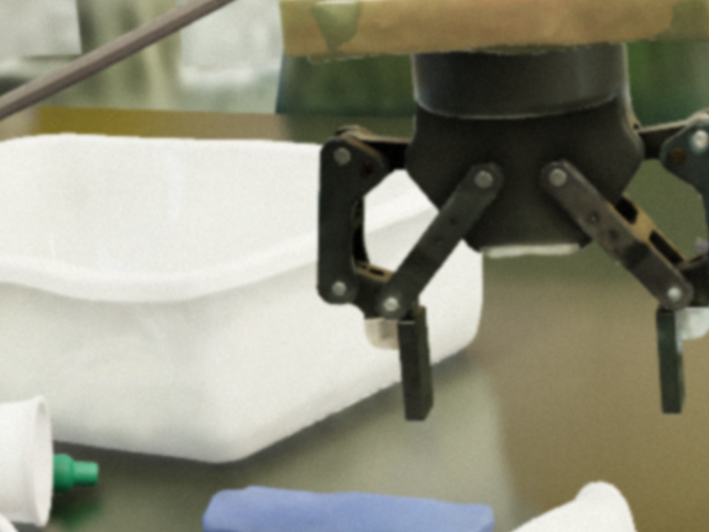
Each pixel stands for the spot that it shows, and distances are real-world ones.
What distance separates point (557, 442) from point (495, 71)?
0.406 meters

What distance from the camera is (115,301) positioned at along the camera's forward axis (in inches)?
46.50

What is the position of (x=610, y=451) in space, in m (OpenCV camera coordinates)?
(0.121, 0.088, 1.177)

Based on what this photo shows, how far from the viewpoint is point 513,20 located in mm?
757

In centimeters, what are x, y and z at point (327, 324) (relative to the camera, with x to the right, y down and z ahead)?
(-1.3, 2.9, 122.9)

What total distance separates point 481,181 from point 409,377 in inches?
3.09

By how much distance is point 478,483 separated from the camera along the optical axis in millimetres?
1152

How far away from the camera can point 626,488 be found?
3.685 ft

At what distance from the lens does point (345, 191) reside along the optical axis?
2.854ft

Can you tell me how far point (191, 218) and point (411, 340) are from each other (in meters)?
0.609

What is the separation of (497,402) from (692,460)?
0.486ft

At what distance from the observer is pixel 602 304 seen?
1438 millimetres

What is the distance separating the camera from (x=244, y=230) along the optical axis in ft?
4.774

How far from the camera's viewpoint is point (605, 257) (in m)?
1.548

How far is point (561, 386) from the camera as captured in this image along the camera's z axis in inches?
50.73

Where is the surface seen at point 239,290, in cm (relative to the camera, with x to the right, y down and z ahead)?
(-5.4, 1.2, 117.9)
